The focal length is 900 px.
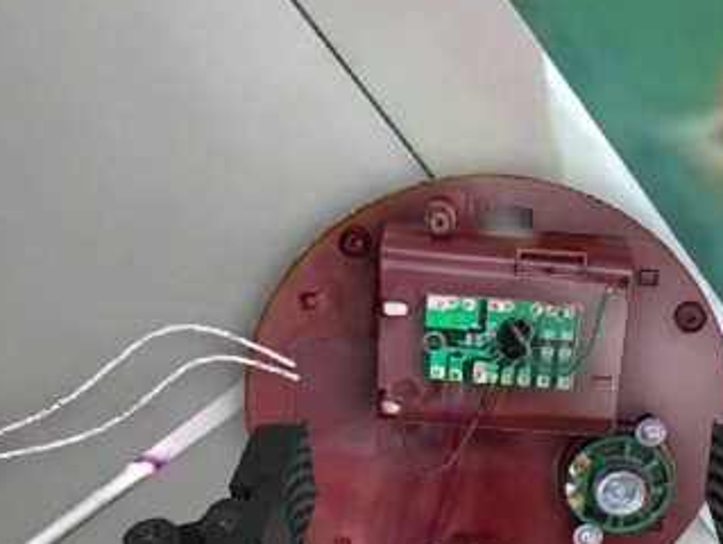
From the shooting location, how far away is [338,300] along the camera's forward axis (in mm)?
227

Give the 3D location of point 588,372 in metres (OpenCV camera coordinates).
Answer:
(0.053, 0.024, 0.205)

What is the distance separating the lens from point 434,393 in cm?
21.3

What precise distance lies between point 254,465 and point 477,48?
0.112m

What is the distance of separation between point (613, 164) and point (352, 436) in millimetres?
96

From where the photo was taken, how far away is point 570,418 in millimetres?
209

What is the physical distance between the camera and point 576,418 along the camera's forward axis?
0.209 metres

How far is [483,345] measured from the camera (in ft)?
0.675

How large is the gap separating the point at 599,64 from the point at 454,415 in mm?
90

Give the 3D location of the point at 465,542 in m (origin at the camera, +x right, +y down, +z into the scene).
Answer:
(0.028, 0.074, 0.241)

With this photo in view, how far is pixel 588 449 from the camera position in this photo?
0.727 ft

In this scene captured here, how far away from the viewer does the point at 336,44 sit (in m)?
0.213

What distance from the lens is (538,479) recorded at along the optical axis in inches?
9.16

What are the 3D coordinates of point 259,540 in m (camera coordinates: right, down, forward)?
(-0.014, 0.039, 0.132)

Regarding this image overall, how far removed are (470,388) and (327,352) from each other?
40mm

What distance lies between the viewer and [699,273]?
0.217 m
